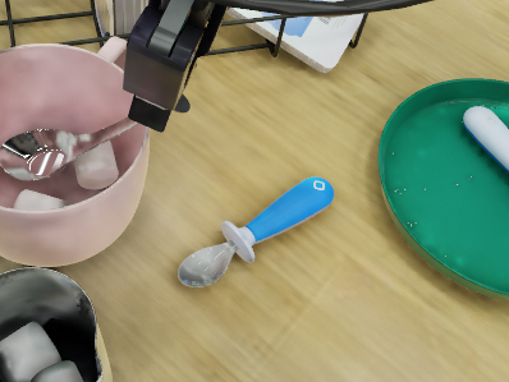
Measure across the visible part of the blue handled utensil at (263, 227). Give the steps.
True size ~ 12.1 cm
Endpoints: (177, 273), (333, 190)
Size in the image = sqrt((333 - 177)**2 + (273 - 190)**2) = 177 px
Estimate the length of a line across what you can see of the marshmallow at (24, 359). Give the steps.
True size ~ 2.7 cm
Endpoints: (9, 336), (35, 374)
Size in the image = sqrt((35 - 9)**2 + (374 - 336)**2) = 46 px
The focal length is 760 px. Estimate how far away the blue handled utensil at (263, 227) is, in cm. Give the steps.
Distance from the camera = focal length * true size / size in the image = 760 * 12.1 / 177 = 52.0 cm
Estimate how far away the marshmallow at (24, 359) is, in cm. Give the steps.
Distance from the camera = focal length * true size / size in the image = 760 * 2.7 / 46 = 44.6 cm
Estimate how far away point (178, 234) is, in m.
0.51
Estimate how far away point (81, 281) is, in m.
0.48
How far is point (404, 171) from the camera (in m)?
0.55
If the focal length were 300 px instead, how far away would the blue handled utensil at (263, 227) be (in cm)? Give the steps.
Distance from the camera = focal length * true size / size in the image = 300 * 12.1 / 177 = 20.5 cm
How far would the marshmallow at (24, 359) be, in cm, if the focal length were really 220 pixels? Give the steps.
Distance from the camera = focal length * true size / size in the image = 220 * 2.7 / 46 = 12.9 cm
